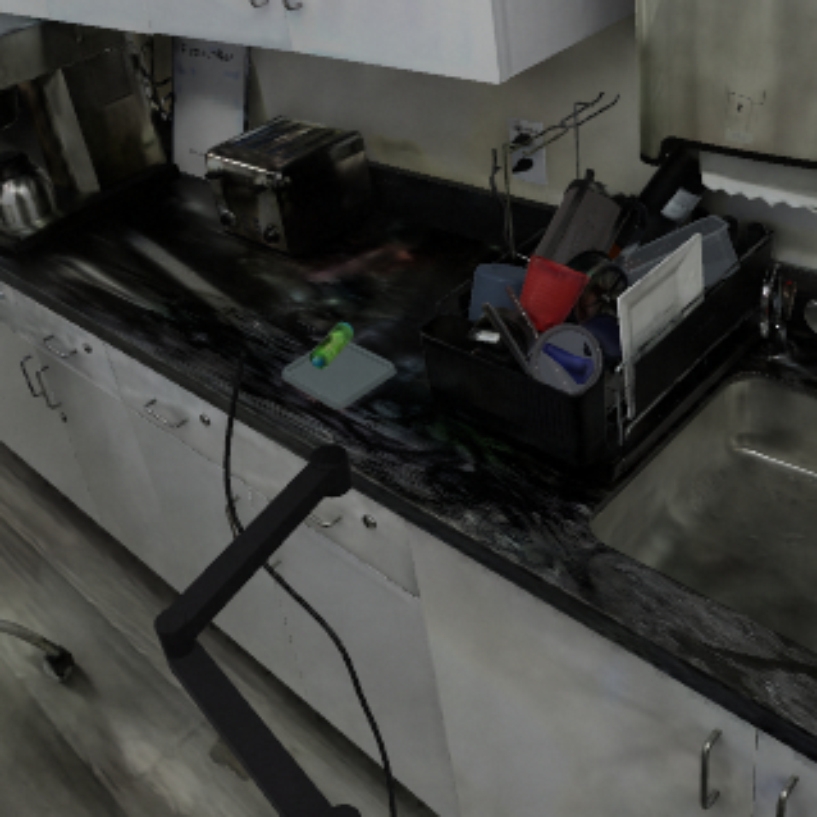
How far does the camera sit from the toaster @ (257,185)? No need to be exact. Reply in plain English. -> Estimated at 1.8 metres.
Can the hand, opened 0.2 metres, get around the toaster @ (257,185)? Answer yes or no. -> no
